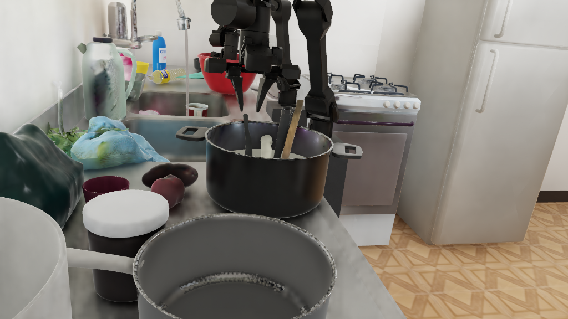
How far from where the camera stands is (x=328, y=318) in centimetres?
50.2

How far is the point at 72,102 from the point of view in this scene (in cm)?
111.0

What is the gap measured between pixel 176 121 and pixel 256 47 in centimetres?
61.4

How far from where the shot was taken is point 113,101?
117.6 centimetres

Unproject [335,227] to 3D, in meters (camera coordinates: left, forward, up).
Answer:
(-0.090, 0.716, -0.117)

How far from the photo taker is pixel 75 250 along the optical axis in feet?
1.396

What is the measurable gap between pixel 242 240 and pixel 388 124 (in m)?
1.641

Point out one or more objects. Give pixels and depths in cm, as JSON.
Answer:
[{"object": "blue plastic bag", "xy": [110, 133], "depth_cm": 91.2}, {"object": "wooden spoon", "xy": [288, 145], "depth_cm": 83.6}, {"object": "chrome tap", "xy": [113, 10], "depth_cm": 148.4}, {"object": "tall green container", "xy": [110, 103], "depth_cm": 117.1}]

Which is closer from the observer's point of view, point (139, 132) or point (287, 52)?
point (139, 132)

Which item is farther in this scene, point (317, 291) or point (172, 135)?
point (172, 135)

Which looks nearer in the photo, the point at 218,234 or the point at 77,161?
the point at 218,234

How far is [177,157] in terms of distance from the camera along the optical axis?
1.340 metres

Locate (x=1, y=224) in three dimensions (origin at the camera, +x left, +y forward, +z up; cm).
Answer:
(22.1, 32.5, -5.1)

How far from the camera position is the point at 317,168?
0.725 metres

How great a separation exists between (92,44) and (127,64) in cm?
32.3

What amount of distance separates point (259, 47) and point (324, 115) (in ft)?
1.382

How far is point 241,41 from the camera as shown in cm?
79.9

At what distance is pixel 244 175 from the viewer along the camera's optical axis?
0.692 m
